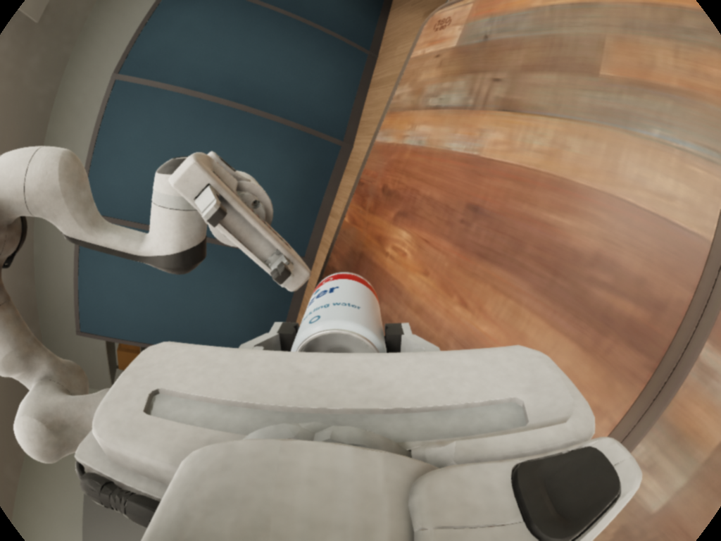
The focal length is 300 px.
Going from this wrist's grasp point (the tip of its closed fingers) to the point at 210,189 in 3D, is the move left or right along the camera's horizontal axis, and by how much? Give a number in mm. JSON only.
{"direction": "left", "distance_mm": 128}

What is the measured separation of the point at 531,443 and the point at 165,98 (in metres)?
2.102

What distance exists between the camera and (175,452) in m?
0.066

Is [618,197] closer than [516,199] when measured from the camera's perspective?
Yes

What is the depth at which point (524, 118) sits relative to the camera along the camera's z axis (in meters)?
0.220

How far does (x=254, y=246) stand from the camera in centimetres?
31.3

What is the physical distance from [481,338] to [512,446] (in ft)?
0.597

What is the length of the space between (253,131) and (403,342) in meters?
1.942

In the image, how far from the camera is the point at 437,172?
1.015 ft

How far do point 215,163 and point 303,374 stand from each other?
29.2 centimetres

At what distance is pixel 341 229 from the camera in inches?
18.55

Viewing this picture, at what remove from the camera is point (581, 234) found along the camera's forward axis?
0.564 feet

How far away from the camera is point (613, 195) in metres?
0.151

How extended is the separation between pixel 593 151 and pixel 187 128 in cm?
198.8

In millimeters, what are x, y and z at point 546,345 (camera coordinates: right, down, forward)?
(136, 55, 183)

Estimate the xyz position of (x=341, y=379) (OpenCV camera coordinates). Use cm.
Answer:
(-0.8, 4.2, 11.0)

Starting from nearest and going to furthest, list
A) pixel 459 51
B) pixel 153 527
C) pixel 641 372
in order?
pixel 153 527, pixel 641 372, pixel 459 51

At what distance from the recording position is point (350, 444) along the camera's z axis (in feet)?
0.216

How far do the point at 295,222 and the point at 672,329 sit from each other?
83.02 inches

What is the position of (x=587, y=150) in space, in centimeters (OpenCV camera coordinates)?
(17.5, -9.3, 16.9)

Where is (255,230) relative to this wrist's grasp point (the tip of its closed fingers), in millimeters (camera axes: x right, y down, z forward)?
(-102, -82, 123)

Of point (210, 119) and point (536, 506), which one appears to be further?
point (210, 119)

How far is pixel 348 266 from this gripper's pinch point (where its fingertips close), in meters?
0.253

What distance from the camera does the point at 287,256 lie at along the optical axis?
328 millimetres

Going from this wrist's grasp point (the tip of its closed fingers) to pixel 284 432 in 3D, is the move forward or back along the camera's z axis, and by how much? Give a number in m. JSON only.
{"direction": "back", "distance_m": 0.114}

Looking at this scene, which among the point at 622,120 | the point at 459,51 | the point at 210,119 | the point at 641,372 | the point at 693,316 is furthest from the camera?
the point at 210,119

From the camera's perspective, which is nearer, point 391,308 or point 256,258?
point 256,258
